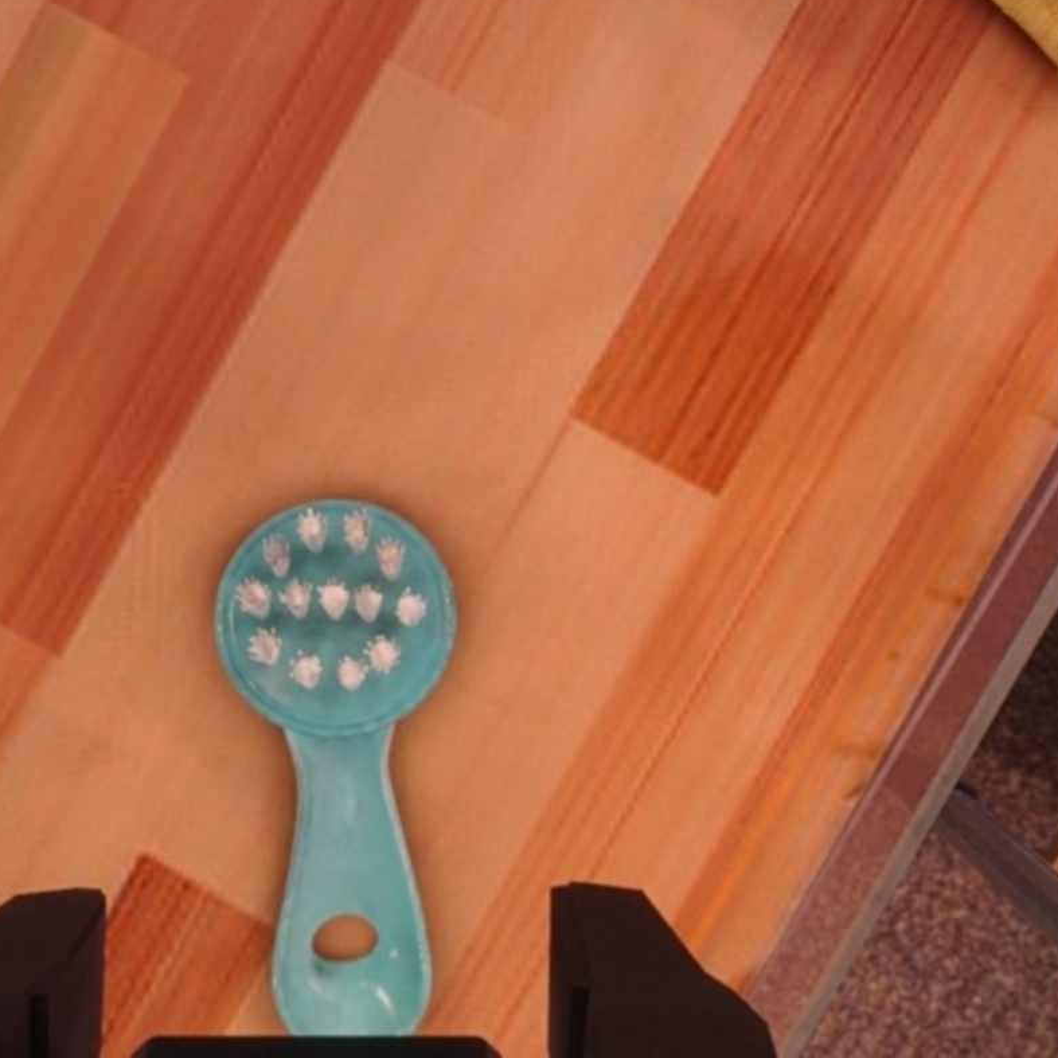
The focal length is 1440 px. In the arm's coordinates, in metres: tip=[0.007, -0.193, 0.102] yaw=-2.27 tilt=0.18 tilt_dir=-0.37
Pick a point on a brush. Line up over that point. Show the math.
Brush: pixel (296, 592)
Going straight down, the gripper lands at: (377, 807)
Offset right in the image ≈ -0.012 m
Offset up in the image ≈ 0.039 m
Image right, in the arm's axes = (cos(yaw), sin(yaw)) = (cos(-2.27), sin(-2.27)) = (-0.644, -0.765)
Image up, in the arm's axes = (-sin(yaw), cos(yaw)) = (0.765, -0.644)
Move = offset right × image right + offset up × image up = -0.012 × (-0.644, -0.765) + 0.039 × (0.765, -0.644) = (0.038, -0.016) m
Goal = tip + move = (0.007, -0.193) + (0.038, -0.016) = (0.045, -0.209) m
Length of the move = √(0.038² + (-0.016)²) = 0.041 m
Lined up before moving (within 0.02 m)? 0.041 ≥ 0.02, so no
